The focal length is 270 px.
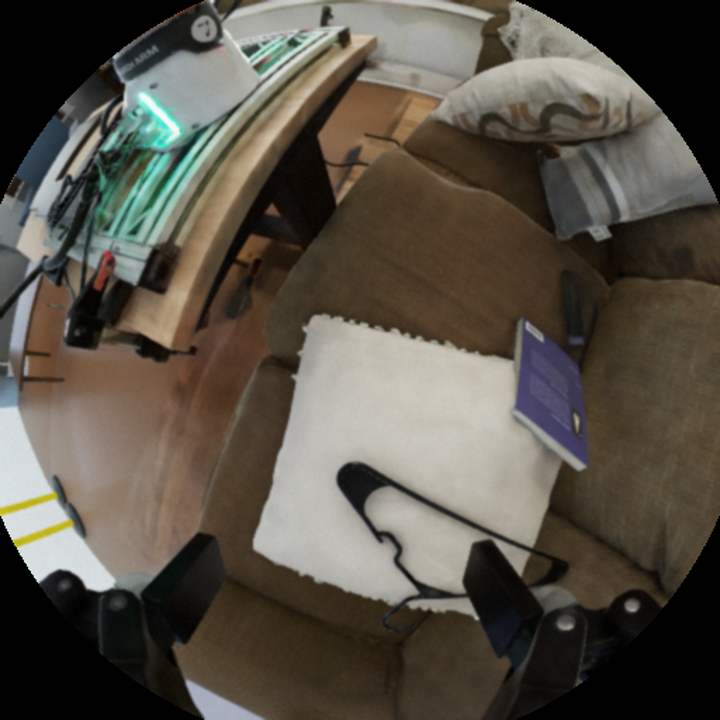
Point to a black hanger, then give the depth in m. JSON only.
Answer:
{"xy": [353, 476], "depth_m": 0.282}

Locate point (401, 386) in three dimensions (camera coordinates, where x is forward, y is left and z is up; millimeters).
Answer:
(329, -51, -32)

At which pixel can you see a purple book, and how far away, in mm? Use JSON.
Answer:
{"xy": [542, 374], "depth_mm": 332}

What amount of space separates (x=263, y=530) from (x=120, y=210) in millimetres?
507

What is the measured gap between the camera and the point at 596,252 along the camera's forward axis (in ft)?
1.469

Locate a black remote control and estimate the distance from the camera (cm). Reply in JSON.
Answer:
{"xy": [570, 283], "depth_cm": 39.7}

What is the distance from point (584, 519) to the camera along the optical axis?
0.936ft

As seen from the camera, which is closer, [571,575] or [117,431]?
[571,575]

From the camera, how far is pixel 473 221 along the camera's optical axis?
1.412 feet

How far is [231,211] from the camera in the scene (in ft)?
0.727

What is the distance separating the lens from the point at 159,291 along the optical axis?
208 mm

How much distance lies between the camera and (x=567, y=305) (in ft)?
1.318

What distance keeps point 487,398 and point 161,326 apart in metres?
0.364

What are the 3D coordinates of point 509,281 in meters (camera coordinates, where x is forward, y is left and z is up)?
(0.438, -0.281, 0.146)

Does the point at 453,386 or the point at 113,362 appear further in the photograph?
the point at 113,362

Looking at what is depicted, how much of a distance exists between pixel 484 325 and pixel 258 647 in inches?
31.24

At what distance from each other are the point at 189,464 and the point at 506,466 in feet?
3.976

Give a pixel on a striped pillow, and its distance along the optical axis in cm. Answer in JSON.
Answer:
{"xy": [606, 182], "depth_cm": 27.3}

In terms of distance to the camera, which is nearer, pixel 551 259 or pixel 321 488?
pixel 321 488

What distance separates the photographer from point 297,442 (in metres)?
0.351

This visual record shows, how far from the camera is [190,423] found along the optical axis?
97.7 cm
